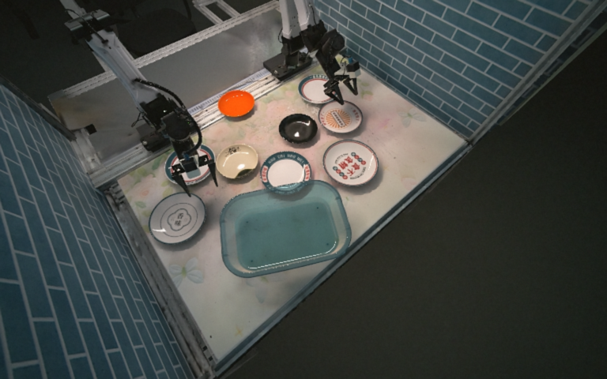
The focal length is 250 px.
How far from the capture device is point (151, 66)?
1.177 m

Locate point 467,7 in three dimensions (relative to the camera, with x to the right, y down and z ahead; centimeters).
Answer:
(50.4, -56.0, 76.5)

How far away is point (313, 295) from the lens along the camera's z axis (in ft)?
4.626

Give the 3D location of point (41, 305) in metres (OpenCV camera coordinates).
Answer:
(-0.403, 0.179, 0.382)

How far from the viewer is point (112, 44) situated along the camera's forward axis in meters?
0.612

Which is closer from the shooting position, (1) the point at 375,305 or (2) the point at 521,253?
(1) the point at 375,305

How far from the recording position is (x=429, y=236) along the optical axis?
5.140 feet

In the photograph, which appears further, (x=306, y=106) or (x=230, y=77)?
(x=230, y=77)

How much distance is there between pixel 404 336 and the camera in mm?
1314

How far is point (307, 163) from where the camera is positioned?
2.937 ft

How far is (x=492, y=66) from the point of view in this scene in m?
0.805

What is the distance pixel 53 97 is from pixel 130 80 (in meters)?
0.787

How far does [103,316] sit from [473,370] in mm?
1598

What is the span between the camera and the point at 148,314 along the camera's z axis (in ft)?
2.116

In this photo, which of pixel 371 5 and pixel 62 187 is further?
pixel 371 5

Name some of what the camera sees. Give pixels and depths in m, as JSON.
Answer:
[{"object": "cream plate", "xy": [247, 159], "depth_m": 0.923}, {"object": "teal plastic bin", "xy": [284, 216], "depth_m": 0.815}, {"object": "white plate", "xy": [174, 228], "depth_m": 0.798}, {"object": "orange plate", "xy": [243, 101], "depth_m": 1.061}, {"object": "black plate", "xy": [288, 130], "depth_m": 0.986}]

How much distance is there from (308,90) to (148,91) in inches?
24.89

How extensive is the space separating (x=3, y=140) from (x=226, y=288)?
0.632 metres
